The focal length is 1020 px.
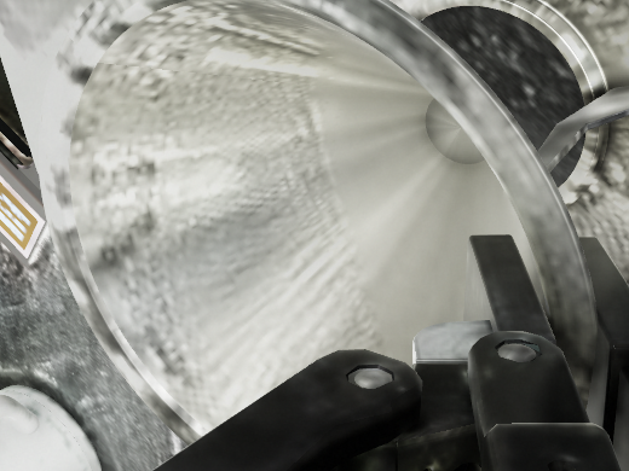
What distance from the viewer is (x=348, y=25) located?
0.14m

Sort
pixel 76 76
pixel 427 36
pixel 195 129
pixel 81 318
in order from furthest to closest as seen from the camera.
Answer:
pixel 81 318
pixel 195 129
pixel 76 76
pixel 427 36

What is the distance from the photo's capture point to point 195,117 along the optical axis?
0.636 feet

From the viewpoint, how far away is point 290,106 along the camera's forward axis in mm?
203

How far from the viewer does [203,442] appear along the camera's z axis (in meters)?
0.11

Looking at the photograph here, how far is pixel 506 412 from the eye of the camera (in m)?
0.11

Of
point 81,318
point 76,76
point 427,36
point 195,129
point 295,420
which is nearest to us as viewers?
point 295,420

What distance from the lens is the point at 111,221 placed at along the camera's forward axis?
0.20 m

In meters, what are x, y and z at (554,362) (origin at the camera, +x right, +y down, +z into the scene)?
(0.029, 0.015, 0.123)

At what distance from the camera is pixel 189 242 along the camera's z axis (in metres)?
0.21

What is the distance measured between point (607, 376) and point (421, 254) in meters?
0.08

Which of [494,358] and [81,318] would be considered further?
[81,318]

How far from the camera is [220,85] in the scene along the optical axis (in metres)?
0.19

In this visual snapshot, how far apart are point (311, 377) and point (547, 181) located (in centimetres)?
4.1

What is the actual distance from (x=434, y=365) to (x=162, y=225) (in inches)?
3.36

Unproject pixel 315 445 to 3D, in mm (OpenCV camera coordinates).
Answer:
(0, 22, 108)

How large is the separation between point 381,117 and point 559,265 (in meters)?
0.09

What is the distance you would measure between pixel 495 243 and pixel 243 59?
5.7 cm

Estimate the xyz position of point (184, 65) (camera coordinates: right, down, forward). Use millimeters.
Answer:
(-23, -30, 180)

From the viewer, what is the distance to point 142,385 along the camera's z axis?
0.20 m

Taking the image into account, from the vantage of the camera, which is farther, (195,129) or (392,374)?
(195,129)

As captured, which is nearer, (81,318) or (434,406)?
(434,406)

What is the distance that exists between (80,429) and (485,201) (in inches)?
12.81
